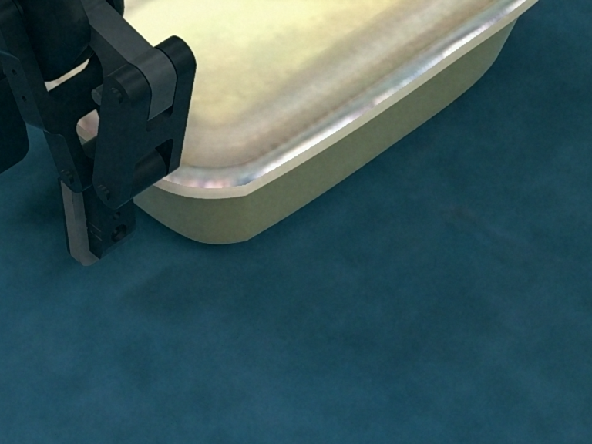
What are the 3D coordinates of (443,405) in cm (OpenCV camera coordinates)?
(4.6, 5.7, 63.2)

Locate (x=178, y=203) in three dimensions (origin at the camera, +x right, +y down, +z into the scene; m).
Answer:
(-0.038, -0.006, 0.652)

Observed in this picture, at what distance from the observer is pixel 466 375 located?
2.099 feet

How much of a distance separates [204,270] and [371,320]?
0.194 ft

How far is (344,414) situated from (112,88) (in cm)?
13.7

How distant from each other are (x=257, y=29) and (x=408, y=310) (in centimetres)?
10.6

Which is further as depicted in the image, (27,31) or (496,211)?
(496,211)

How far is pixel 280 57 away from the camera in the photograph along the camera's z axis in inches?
26.14

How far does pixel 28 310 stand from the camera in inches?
26.05

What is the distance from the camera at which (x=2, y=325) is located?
2.156 ft

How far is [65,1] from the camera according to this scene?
1.840ft

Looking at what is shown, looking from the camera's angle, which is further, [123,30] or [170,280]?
[170,280]

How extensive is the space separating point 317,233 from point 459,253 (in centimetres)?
4.8

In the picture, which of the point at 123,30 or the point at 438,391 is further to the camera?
the point at 438,391

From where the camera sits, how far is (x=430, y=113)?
0.710 meters

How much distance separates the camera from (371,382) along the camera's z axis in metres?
0.638

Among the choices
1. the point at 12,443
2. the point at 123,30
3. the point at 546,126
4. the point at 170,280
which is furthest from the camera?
the point at 546,126

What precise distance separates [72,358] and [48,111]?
0.093m

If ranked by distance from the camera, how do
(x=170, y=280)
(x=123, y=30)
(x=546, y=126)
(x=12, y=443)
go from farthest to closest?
(x=546, y=126) → (x=170, y=280) → (x=12, y=443) → (x=123, y=30)

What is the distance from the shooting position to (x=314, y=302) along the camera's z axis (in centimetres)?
66.2

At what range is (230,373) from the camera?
0.642 m

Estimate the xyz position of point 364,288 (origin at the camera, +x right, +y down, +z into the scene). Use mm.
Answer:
(23, 22, 666)

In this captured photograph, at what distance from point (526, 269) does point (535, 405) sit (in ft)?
0.189
